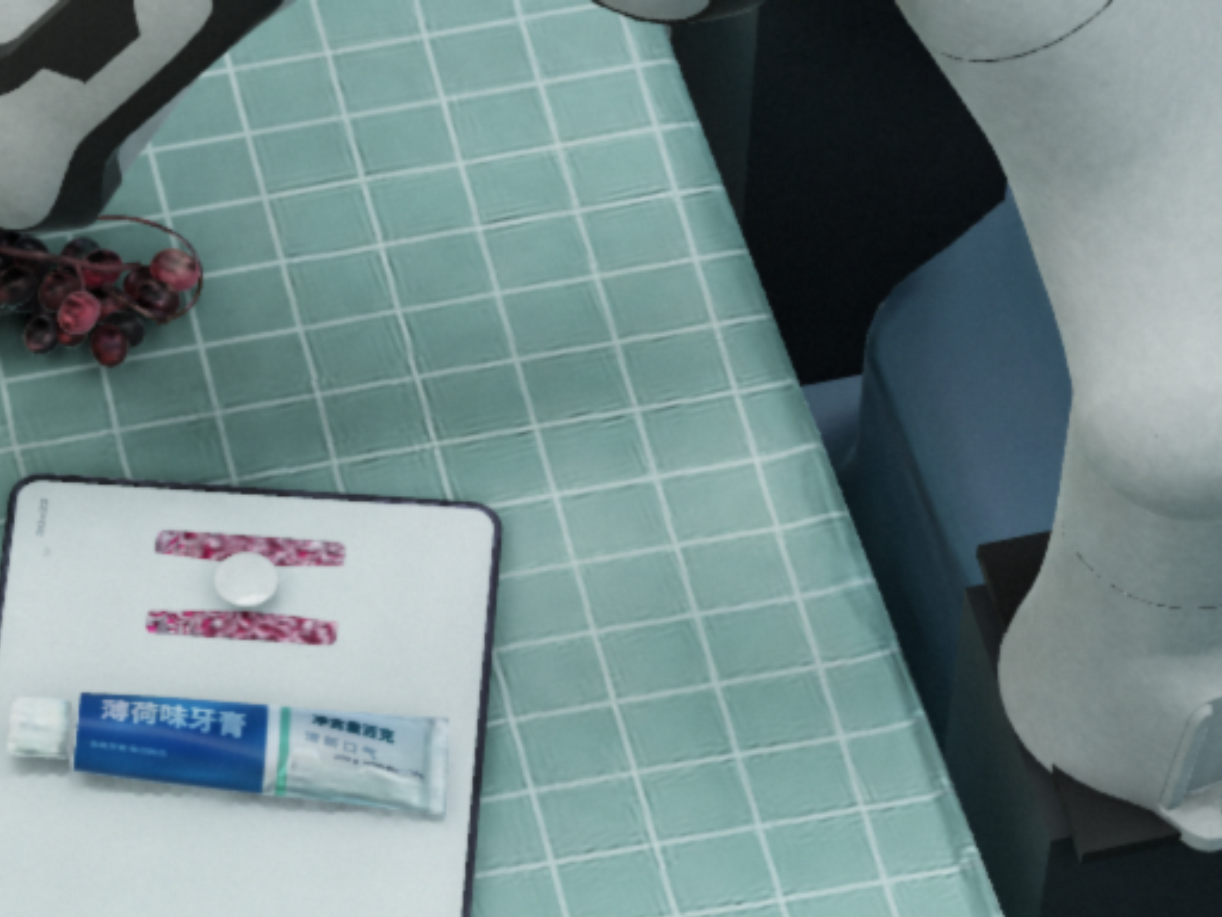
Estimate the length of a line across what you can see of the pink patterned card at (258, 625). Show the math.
Actual size ≈ 8.6 cm
Opposite edges: (146, 618), (335, 631)
Size in pixels = √((335 − 146)² + (631 − 618)²) = 189 px
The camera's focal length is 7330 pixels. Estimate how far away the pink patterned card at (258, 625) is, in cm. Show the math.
Depth = focal length × actual size ÷ size in pixels = 7330 × 8.6 ÷ 189 = 333.5 cm
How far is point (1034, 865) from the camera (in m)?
3.33
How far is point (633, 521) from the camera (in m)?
3.36
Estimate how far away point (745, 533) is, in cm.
336.2
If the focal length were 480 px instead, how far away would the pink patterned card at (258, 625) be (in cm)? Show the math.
Depth = focal length × actual size ÷ size in pixels = 480 × 8.6 ÷ 189 = 21.8 cm
